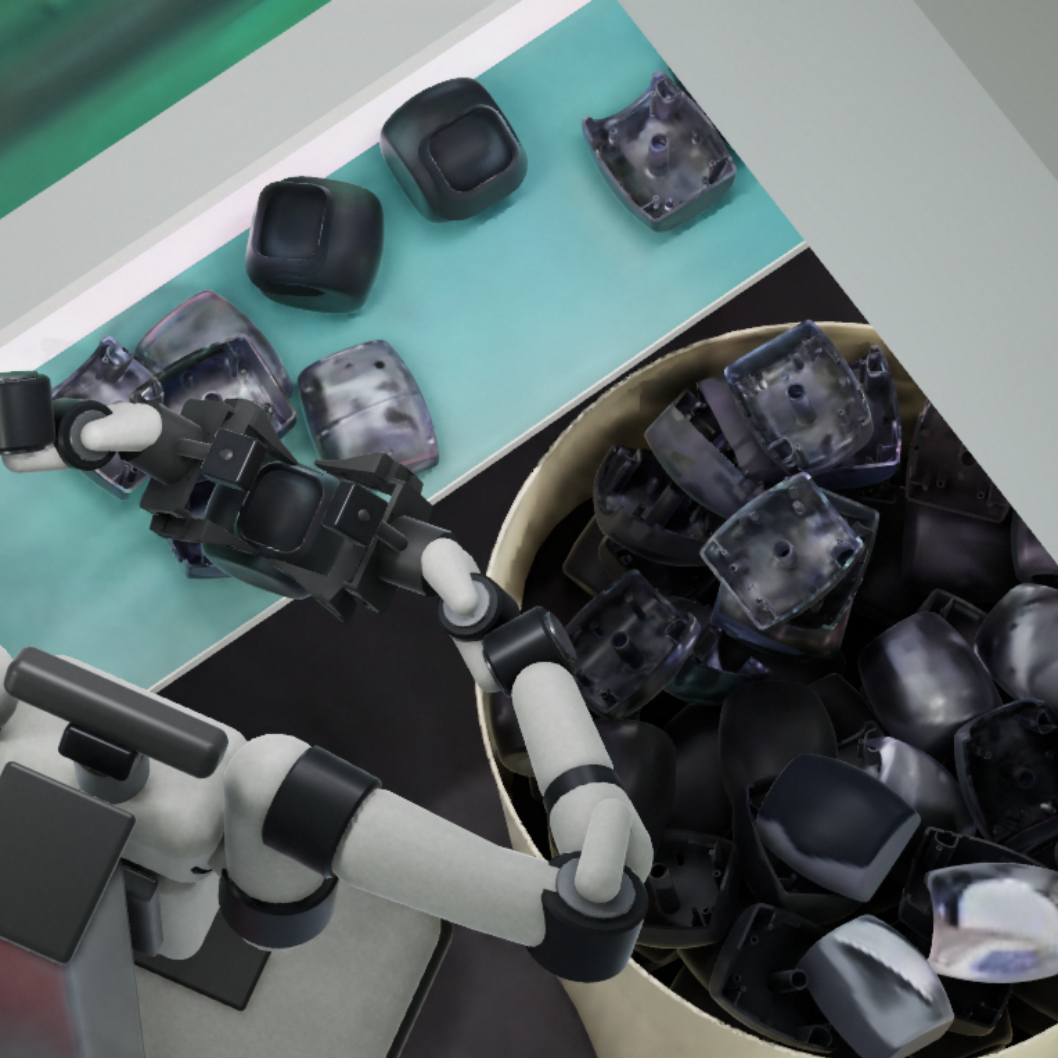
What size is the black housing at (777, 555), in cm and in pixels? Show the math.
Physical span: about 12.1 cm
Edges: (730, 594), (835, 509)
Span in the image = sqrt((835 - 730)^2 + (594 - 509)^2) = 135 px
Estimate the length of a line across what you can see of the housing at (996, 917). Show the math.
Physical span: about 10.5 cm
Edges: (996, 863), (996, 982)
Span in the image = 982 - 863 = 119 px
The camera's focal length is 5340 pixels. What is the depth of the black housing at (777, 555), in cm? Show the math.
Distance from the camera = focal length * physical span / span in the image = 5340 * 12.1 / 135 = 478.6 cm
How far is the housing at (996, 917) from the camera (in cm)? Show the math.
Distance from the camera = focal length * physical span / span in the image = 5340 * 10.5 / 119 = 471.2 cm
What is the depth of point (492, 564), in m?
4.81
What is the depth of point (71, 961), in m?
4.10
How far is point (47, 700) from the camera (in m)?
4.13
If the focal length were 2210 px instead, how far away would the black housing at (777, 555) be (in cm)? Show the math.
Distance from the camera = focal length * physical span / span in the image = 2210 * 12.1 / 135 = 198.1 cm
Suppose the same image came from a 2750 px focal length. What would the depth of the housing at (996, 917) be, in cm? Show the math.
Distance from the camera = focal length * physical span / span in the image = 2750 * 10.5 / 119 = 242.6 cm
